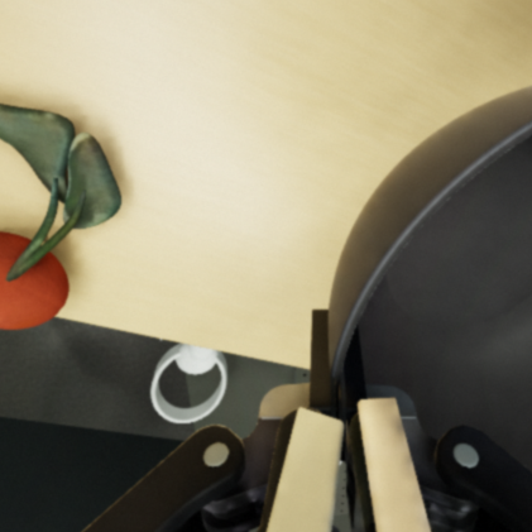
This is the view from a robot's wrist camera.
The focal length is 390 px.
**How far must you still advance to be level with the red plush vegetable near (9, 268)?**
It's 130 mm.

**Is the red plush vegetable near (9, 268) left or right of the robot hand?**
It's left for the red plush vegetable near (9, 268).

